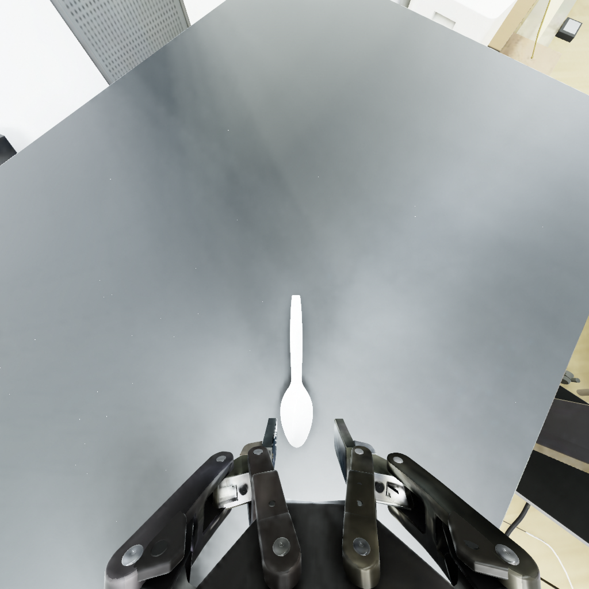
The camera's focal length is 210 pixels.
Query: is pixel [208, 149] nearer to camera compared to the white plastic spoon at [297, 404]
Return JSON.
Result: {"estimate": false}
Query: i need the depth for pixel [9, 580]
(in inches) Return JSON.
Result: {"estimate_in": 7.0}
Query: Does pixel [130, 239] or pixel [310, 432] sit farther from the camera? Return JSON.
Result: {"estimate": "pixel [130, 239]"}
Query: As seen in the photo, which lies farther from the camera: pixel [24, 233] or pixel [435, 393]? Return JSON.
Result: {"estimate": "pixel [24, 233]"}
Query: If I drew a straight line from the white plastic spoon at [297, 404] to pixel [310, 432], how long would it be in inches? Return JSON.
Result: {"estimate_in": 1.2}
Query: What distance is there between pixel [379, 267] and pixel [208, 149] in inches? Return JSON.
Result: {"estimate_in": 10.9}
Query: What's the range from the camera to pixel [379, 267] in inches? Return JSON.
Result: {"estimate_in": 9.9}
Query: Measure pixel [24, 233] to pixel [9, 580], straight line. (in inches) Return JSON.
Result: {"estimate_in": 13.2}
